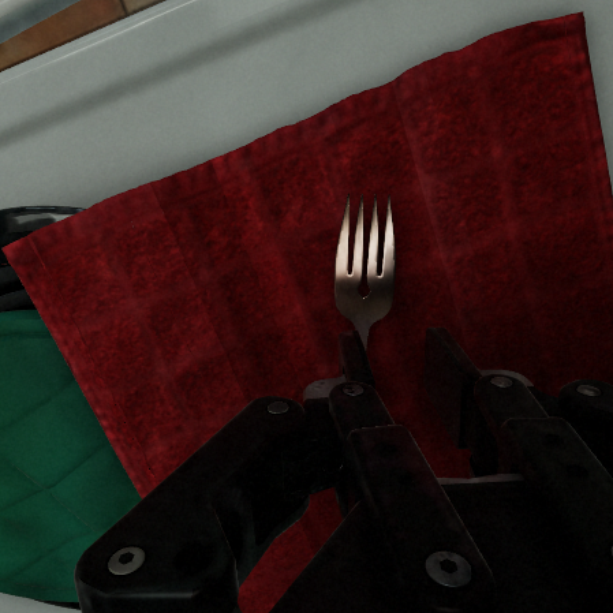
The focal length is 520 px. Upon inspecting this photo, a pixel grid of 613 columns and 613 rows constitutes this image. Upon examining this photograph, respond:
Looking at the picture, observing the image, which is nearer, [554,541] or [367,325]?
[554,541]

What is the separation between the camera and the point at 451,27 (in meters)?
0.208

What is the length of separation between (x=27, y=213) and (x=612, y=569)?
0.246 metres

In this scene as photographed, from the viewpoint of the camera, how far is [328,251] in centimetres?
23.4

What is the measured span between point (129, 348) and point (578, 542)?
201 millimetres

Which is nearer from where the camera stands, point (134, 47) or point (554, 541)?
point (554, 541)

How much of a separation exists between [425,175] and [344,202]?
0.036 meters

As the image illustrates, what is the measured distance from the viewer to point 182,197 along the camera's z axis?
22.2 cm

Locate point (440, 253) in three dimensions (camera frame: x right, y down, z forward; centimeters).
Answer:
(6.0, -2.4, 23.5)

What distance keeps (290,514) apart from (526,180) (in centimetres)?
17.5

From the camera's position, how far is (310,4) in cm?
20.2

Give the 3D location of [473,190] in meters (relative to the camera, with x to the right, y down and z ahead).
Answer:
(0.072, -0.050, 0.224)

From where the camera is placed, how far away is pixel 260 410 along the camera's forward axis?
0.117 m

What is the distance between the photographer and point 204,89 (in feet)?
0.713

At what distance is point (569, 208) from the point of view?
8.91 inches

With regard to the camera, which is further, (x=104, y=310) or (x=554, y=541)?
(x=104, y=310)

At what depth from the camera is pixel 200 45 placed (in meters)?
0.207

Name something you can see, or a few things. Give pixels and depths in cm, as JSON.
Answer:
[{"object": "fork", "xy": [380, 303], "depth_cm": 22.6}]
